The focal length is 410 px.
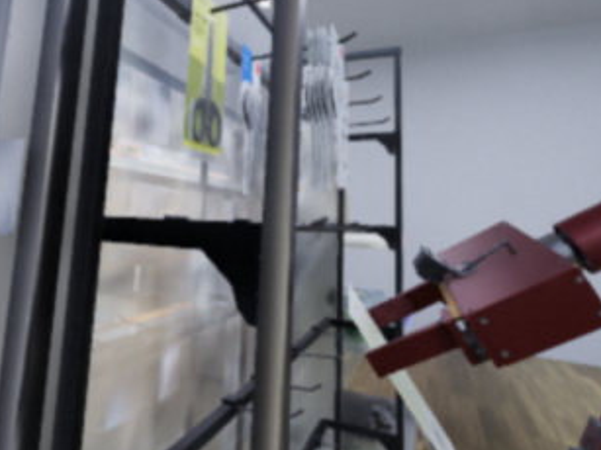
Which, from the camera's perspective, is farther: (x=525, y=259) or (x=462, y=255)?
(x=462, y=255)

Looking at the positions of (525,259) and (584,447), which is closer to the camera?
(525,259)

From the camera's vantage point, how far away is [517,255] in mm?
383

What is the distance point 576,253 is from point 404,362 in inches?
6.57

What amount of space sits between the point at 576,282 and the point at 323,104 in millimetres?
361

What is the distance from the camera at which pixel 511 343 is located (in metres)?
0.34

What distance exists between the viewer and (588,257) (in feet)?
1.22

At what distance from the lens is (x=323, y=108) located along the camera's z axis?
579mm

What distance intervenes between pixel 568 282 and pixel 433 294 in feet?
0.51

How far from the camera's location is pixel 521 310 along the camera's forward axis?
13.06 inches

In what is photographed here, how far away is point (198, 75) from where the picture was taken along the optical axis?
460 millimetres

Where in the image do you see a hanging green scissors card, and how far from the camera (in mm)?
[208,73], 468 mm

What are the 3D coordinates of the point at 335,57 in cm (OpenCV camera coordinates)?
(4.9, -24.4, 57.8)

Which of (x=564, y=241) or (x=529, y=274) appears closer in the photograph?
(x=529, y=274)

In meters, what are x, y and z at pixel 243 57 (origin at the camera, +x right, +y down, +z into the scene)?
(-0.089, -0.259, 0.598)

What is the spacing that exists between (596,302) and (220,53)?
444 mm

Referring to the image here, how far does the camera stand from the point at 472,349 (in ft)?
1.16

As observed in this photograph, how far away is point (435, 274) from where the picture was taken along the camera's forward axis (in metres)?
0.41
